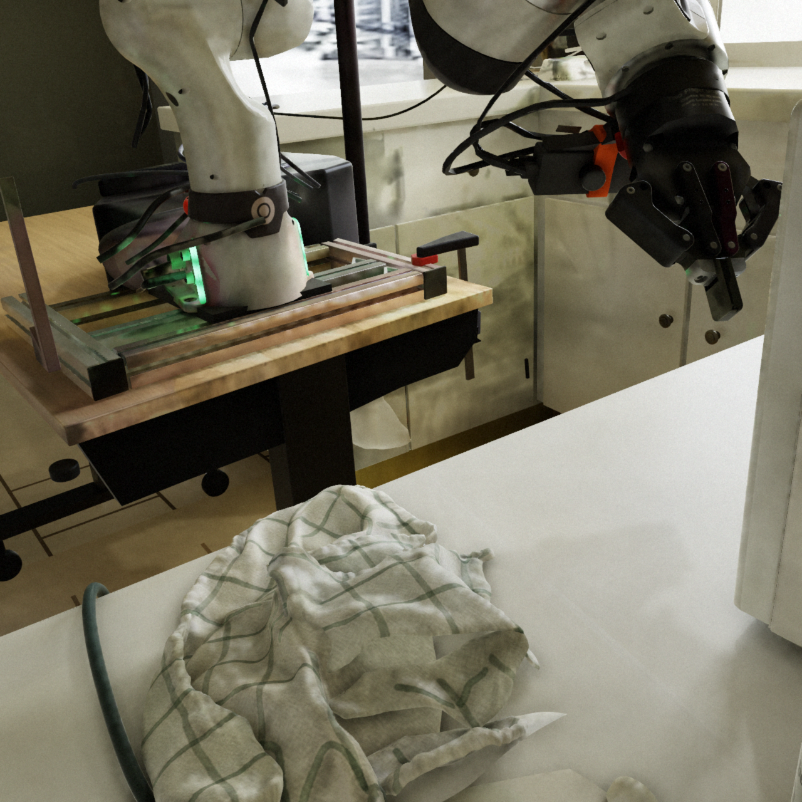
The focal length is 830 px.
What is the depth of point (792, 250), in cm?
40.7
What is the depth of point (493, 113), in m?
2.004
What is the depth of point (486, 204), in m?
2.115
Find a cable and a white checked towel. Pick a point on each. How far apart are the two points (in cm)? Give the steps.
Cable: pixel (108, 703), depth ≈ 45.8 cm
White checked towel: pixel (361, 679), depth ≈ 43.5 cm
Difference across the image ≈ 14.3 cm
Depth difference = 45.8 − 43.5 = 2.3 cm
Distance = √(difference across the image² + depth difference²) = √(14.3² + 2.3²) = 14.5 cm
